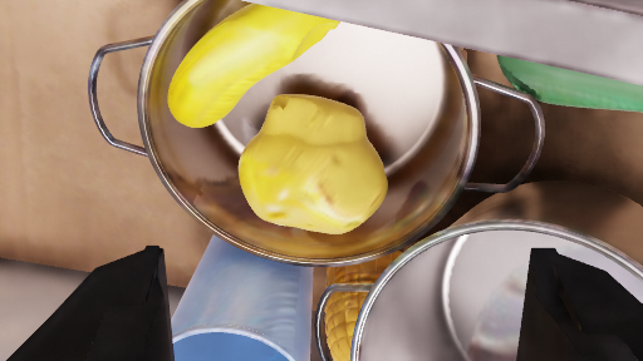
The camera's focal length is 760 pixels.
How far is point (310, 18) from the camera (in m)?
0.195
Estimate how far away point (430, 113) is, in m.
0.232
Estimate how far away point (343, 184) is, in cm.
21.8
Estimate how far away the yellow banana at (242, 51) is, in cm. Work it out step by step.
Real size ≈ 1.9 cm
Opposite edges: (219, 22), (263, 77)
Size in the image = √((263 - 219)² + (77 - 22)²) = 70 px
Distance from the camera = focal length · real size / size in the image = 760 · 1.9 / 70 = 20.6 cm
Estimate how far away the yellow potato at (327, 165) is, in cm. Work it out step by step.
Real size ≈ 4.3 cm
Opposite edges: (242, 150), (385, 176)
Size in the image = √((385 - 242)² + (176 - 150)²) = 145 px
Distance from the camera = focal length · real size / size in the image = 760 · 4.3 / 145 = 22.5 cm
